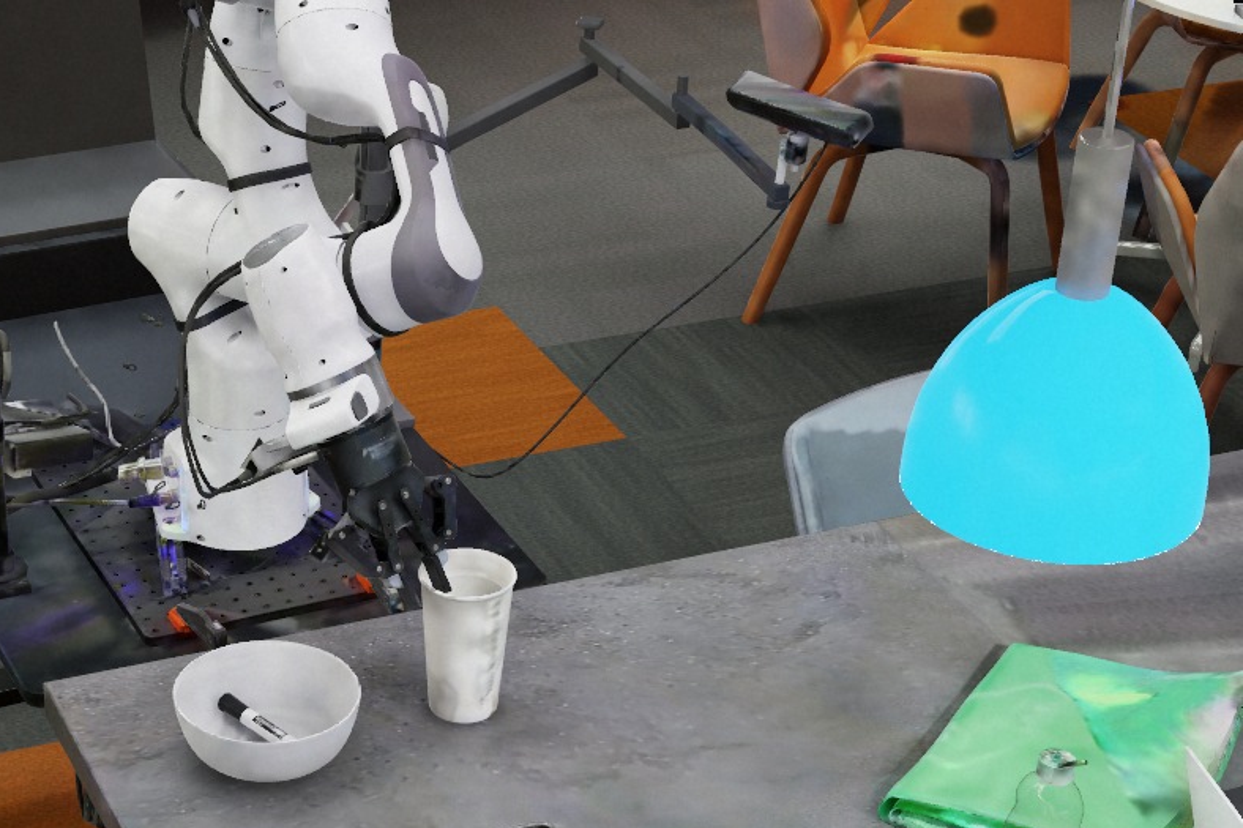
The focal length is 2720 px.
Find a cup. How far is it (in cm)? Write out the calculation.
Pixel: (481, 590)
Edges: (467, 548), (467, 723)
Size in pixels = 723 - 548 = 175 px
Actual size ≈ 16.5 cm
Depth = focal length × actual size / size in pixels = 2720 × 16.5 / 175 = 256.5 cm
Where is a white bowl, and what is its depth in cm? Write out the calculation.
Pixel: (306, 693)
Edges: (175, 711), (358, 711)
Size in pixels = 358 - 175 = 183 px
Actual size ≈ 16.4 cm
Depth = focal length × actual size / size in pixels = 2720 × 16.4 / 183 = 243.8 cm
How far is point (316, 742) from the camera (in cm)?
243.0
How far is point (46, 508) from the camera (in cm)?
313.0
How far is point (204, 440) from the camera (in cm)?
294.2
